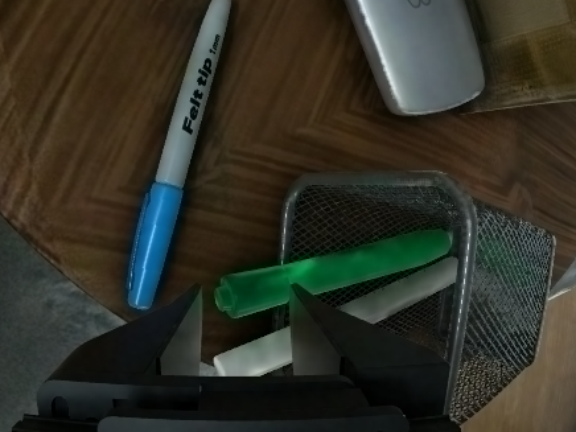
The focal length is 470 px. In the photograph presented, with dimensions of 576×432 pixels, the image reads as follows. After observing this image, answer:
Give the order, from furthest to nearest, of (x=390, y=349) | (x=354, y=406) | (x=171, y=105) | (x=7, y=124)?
1. (x=171, y=105)
2. (x=7, y=124)
3. (x=390, y=349)
4. (x=354, y=406)

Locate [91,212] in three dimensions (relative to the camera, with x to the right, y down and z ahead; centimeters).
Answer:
(-7.8, -0.2, 17.6)

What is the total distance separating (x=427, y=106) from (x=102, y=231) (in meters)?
0.155

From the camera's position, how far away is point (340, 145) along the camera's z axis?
0.226 metres

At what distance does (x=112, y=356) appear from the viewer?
0.089 metres

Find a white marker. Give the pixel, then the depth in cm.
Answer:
(414, 286), 23.0 cm

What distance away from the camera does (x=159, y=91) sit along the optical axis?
0.186 m

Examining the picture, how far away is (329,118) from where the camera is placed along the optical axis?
0.223m

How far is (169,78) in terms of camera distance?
0.616ft

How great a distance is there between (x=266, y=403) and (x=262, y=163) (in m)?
0.144

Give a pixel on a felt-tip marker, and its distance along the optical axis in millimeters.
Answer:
(213,24), 184 millimeters

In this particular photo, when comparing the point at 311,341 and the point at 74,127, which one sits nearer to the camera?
the point at 311,341

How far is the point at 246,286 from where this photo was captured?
0.607 ft

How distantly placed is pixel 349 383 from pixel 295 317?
0.218 feet

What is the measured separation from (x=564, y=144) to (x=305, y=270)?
251mm

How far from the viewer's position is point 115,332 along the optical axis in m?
0.104

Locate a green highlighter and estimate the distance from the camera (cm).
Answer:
(255, 293), 18.6 cm

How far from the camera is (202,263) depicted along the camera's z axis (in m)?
0.198

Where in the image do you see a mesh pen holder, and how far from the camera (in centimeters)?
[463,307], 13.2 centimeters

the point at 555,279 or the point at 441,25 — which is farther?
the point at 555,279

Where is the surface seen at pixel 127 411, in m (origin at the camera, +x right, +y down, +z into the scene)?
(-0.025, 0.031, 0.067)
